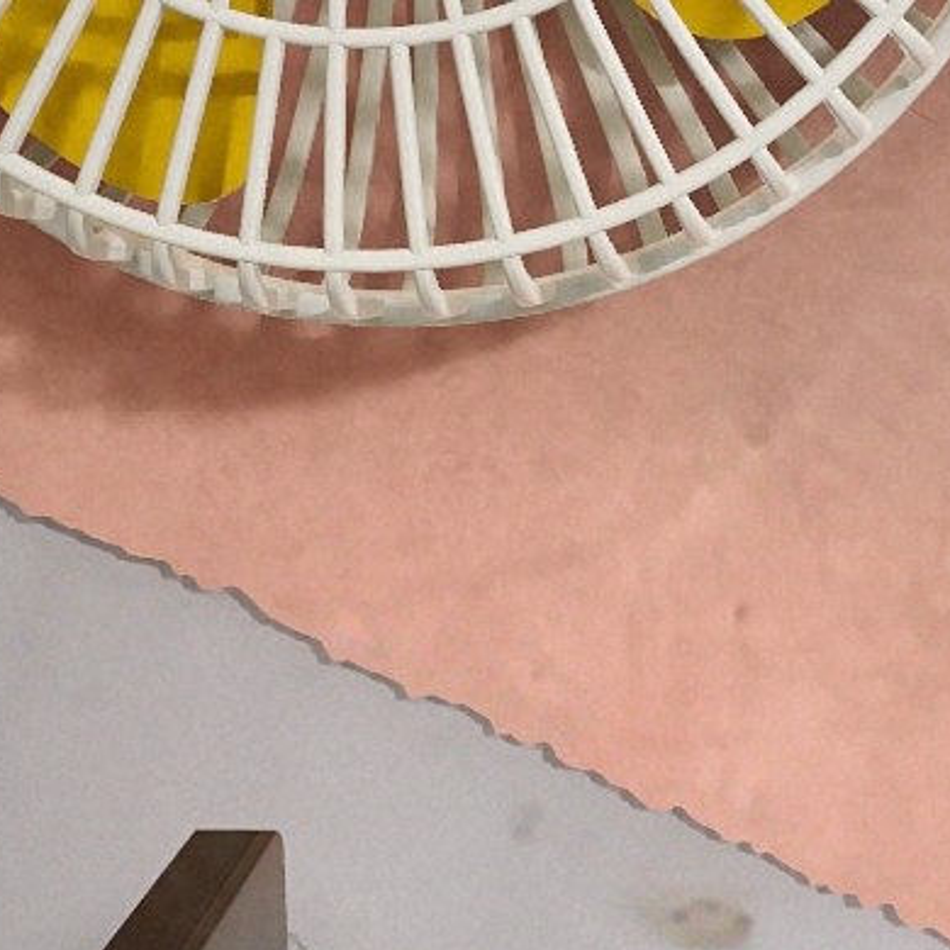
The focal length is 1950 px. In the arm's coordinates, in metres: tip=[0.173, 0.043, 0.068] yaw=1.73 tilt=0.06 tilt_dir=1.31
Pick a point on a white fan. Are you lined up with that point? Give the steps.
White fan: at (152, 118)
Spot straight below the gripper: (625, 614)
Gap right in the picture ≈ -0.052 m
Gap up in the picture ≈ 0.066 m
Picture right, in the arm's axes = (cos(yaw), sin(yaw)) = (cos(1.73), sin(1.73)) = (-0.159, 0.987)
Picture up, in the arm's axes = (-sin(yaw), cos(yaw)) = (-0.987, -0.159)
Move = gap right * picture right + gap up * picture up = -0.052 * (-0.159, 0.987) + 0.066 * (-0.987, -0.159) = (-0.057, -0.062) m
New position = tip + move = (0.173, 0.043) + (-0.057, -0.062) = (0.116, -0.019) m
Length of the move = sqrt((-0.057)^2 + (-0.062)^2) = 0.084 m
Lined up (within 0.02 m)? 0.084 >= 0.02, so no
